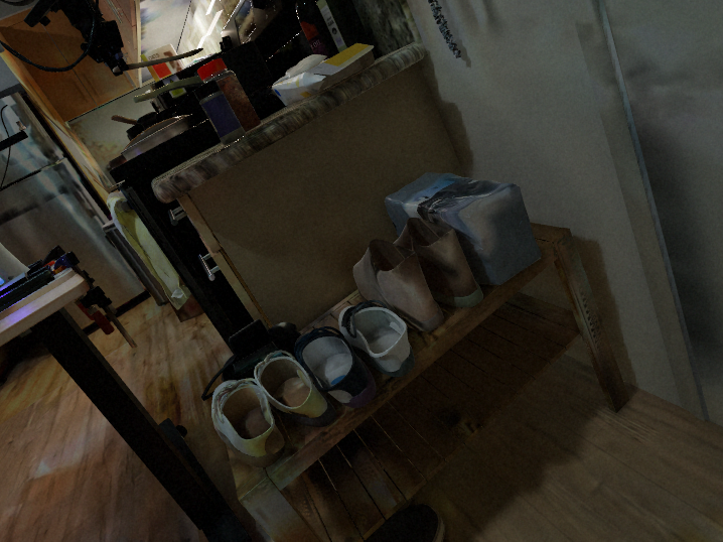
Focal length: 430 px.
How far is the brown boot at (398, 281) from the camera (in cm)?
77.0
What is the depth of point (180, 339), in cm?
231.6
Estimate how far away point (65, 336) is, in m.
0.888
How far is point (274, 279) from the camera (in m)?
0.876
